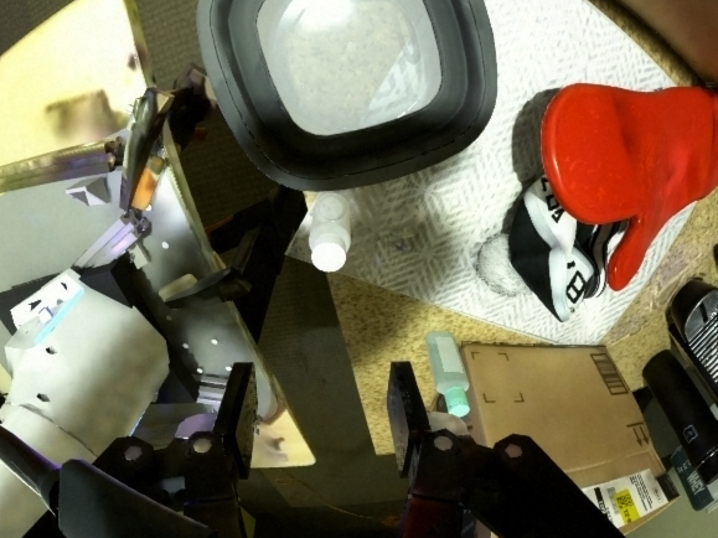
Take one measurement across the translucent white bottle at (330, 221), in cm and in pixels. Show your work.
Actual size: about 3.2 cm
Edge pixels: (311, 220), (349, 223)
Size in the image = sqrt((349 - 311)^2 + (223 - 220)^2) = 38 px
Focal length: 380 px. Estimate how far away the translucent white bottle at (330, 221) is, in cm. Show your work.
Depth = focal length * actual size / size in the image = 380 * 3.2 / 38 = 32.0 cm
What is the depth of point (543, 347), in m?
0.439
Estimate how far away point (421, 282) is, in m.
0.400
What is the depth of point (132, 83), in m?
0.270
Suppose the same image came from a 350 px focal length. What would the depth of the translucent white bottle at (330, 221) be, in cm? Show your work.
Depth = focal length * actual size / size in the image = 350 * 3.2 / 38 = 29.5 cm
